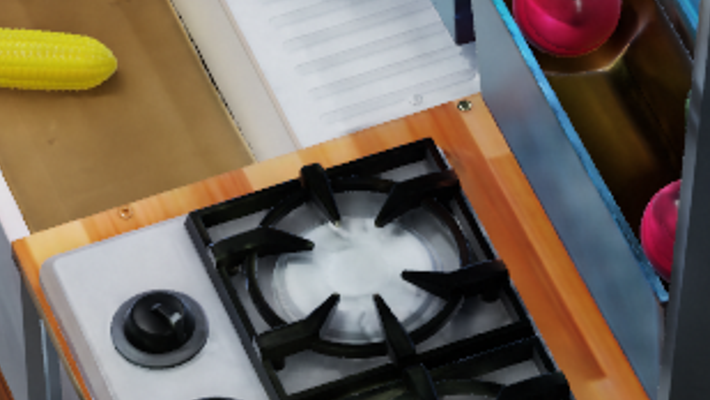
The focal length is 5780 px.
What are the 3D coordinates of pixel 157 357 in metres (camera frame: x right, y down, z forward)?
(-0.099, 0.079, 2.900)

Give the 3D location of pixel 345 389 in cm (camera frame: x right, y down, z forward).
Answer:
(-0.5, 9.4, 287.8)

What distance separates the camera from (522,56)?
2.832 m

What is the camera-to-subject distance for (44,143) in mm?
3126

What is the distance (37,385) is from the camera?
306.5cm

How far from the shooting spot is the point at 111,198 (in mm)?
3102

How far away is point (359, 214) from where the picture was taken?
2.960m

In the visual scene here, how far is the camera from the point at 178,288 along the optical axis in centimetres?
293.2

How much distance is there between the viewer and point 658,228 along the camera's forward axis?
108.80 inches

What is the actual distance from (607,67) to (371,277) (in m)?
0.166

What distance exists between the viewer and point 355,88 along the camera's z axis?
3.036m

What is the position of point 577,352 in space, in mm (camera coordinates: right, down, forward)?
(113, 77, 2920)

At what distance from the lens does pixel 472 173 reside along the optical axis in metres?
2.996
